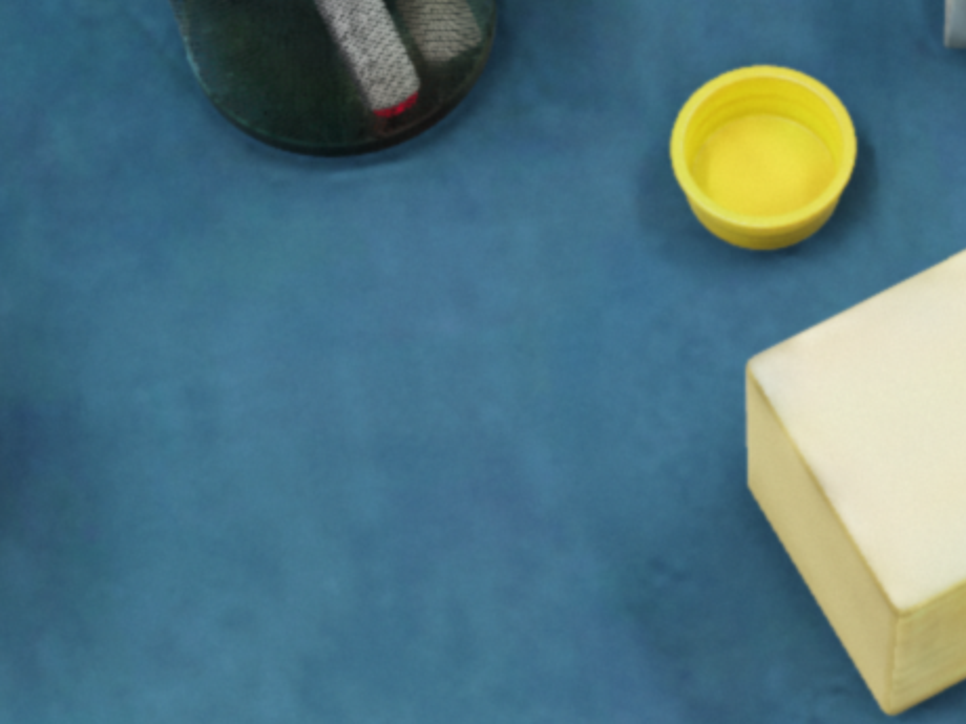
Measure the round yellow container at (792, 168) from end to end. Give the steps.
Real size ≈ 4.8 cm
Endpoints: (718, 236), (800, 73)
Apparent size = √((800 − 718)² + (236 − 73)²) = 182 px
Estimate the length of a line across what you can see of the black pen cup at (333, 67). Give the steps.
Real size ≈ 8.0 cm
Endpoints: (191, 67), (484, 67)
Apparent size = 484 − 191 = 293 px
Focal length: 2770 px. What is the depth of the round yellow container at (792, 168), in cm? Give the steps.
Distance = focal length × real size ÷ apparent size = 2770 × 4.8 ÷ 182 = 73.1 cm
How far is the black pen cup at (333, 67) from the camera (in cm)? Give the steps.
Distance = focal length × real size ÷ apparent size = 2770 × 8.0 ÷ 293 = 75.6 cm
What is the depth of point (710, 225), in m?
0.72
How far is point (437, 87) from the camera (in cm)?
72.5
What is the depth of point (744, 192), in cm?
72.8
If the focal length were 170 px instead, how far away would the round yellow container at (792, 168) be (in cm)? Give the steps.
Distance = focal length × real size ÷ apparent size = 170 × 4.8 ÷ 182 = 4.5 cm
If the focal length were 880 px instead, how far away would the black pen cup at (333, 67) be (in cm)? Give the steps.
Distance = focal length × real size ÷ apparent size = 880 × 8.0 ÷ 293 = 24.0 cm
